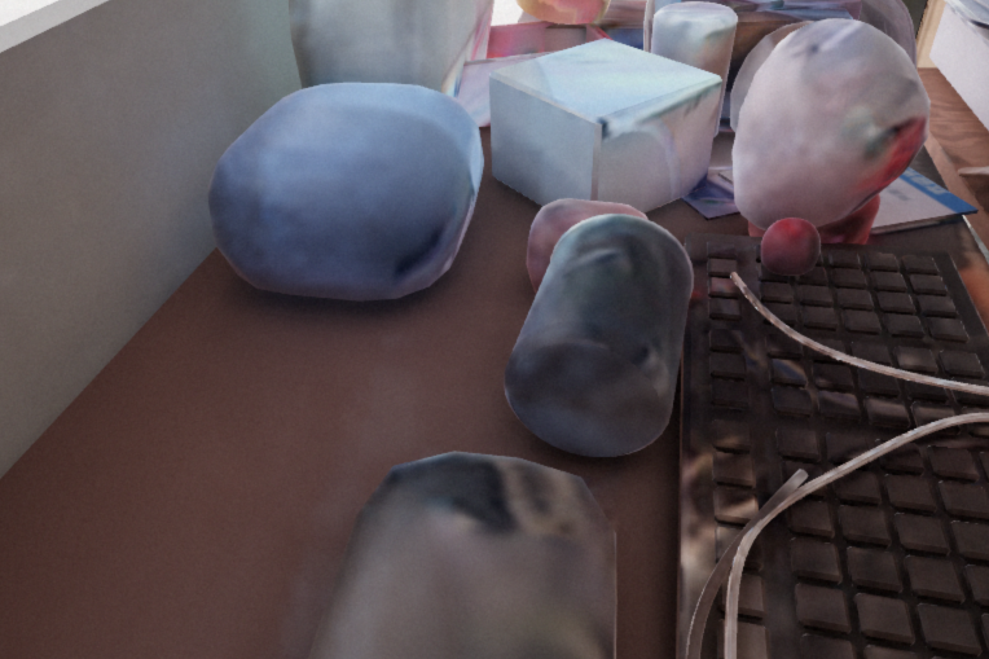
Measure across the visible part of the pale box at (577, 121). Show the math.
Real span ≈ 14.8 cm
Endpoints: (490, 116), (714, 131)
Apparent span = sqrt((714 - 490)^2 + (131 - 116)^2) = 225 px
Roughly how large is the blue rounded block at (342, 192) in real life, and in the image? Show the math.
Real span ≈ 15.2 cm
Endpoints: (208, 192), (477, 192)
Apparent span = 477 - 208 = 269 px
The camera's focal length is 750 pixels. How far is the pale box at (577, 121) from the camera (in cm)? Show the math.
Depth = focal length * real span / apparent span = 750 * 14.8 / 225 = 49.3 cm
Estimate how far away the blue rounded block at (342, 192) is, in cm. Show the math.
Depth = focal length * real span / apparent span = 750 * 15.2 / 269 = 42.4 cm
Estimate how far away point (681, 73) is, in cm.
48.3
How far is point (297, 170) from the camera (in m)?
0.40
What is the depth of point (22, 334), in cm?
35.9
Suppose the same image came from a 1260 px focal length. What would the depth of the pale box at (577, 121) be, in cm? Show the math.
Depth = focal length * real span / apparent span = 1260 * 14.8 / 225 = 82.9 cm
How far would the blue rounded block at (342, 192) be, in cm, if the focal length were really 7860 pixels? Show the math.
Depth = focal length * real span / apparent span = 7860 * 15.2 / 269 = 444.1 cm
